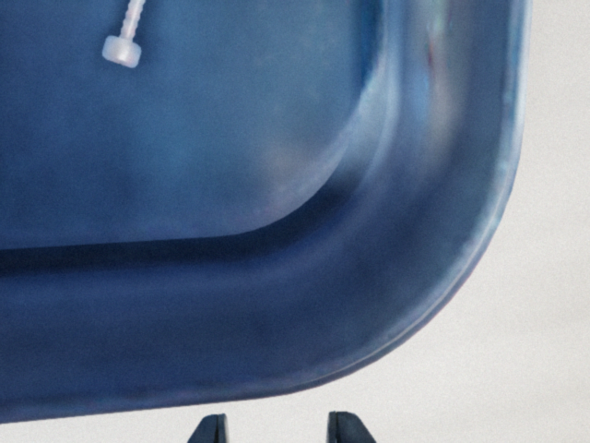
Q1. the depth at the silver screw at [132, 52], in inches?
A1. ~6 inches.

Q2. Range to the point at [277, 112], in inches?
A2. ~7 inches.

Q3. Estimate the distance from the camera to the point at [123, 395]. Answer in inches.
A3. ~5 inches.

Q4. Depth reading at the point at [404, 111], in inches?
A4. ~6 inches.

